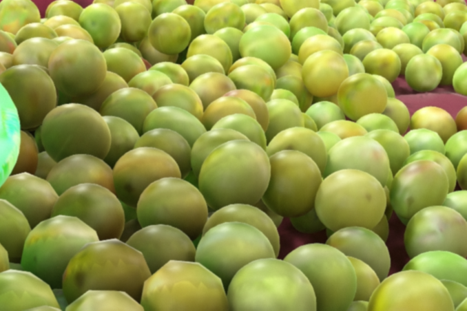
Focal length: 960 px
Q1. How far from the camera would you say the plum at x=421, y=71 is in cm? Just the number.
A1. 80.1

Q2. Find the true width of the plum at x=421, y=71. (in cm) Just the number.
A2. 3.0

